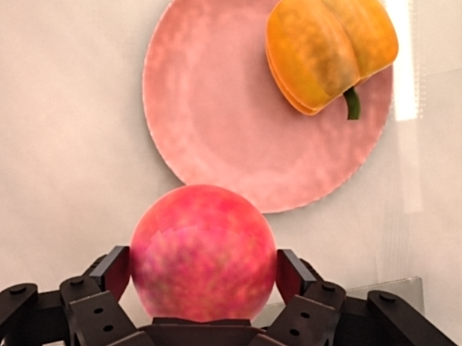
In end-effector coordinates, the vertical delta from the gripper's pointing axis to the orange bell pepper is 12 cm up.
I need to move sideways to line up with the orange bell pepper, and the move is 8 cm to the right.
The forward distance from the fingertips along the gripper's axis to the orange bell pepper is 3 cm.
